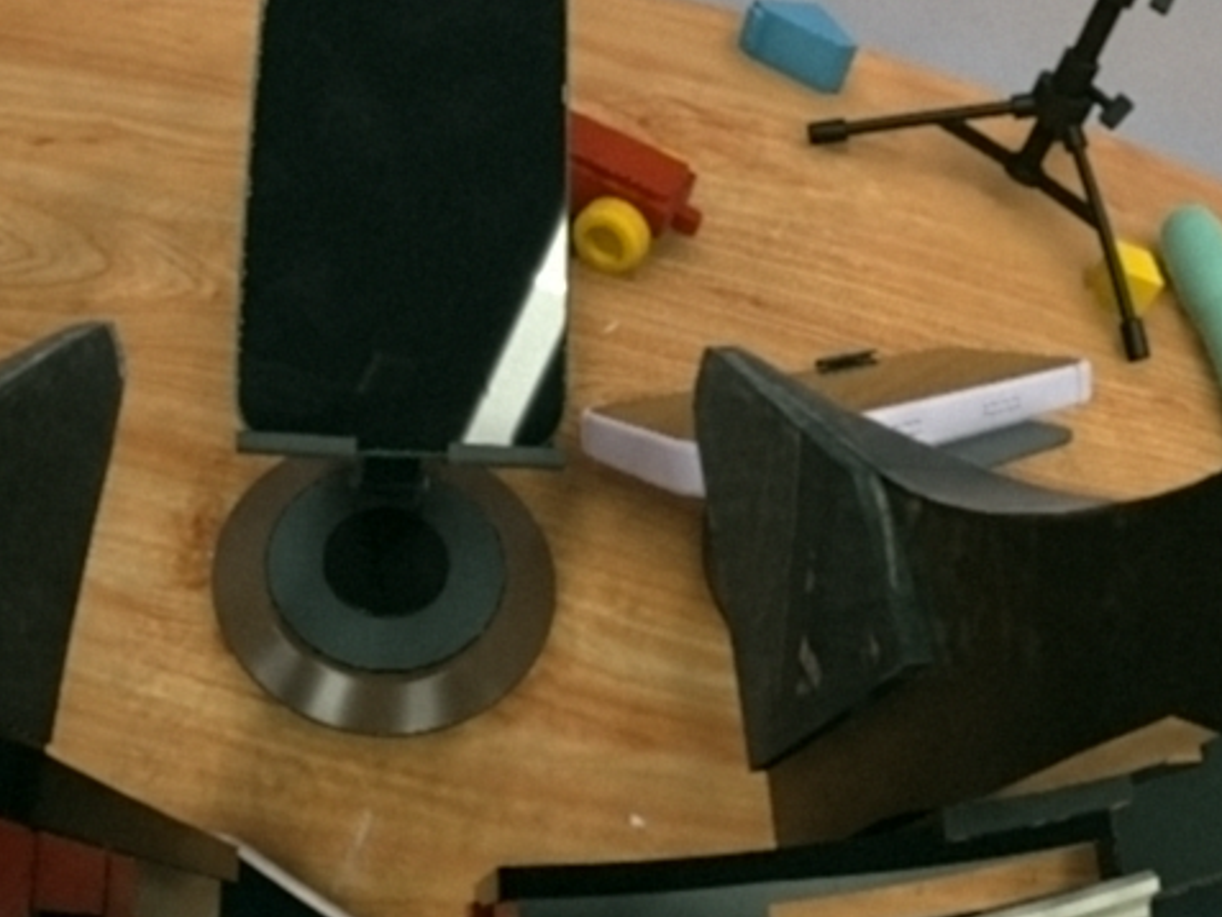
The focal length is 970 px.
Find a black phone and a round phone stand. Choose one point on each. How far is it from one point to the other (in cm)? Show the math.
Black phone: at (406, 298), depth ≈ 20.4 cm
Round phone stand: at (441, 628), depth ≈ 24.3 cm
Gap in the image plane ≈ 8.4 cm
Depth gap = 24.3 - 20.4 = 3.9 cm
Total distance = √(gap in the image plane² + depth gap²) = √(8.4² + 3.9²) = 9.3 cm
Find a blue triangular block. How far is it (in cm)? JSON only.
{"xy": [805, 47], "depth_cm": 48.1}
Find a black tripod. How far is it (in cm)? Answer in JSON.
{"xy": [1077, 67], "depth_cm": 37.6}
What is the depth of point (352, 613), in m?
0.242
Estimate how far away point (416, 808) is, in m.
0.218
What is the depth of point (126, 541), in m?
0.257
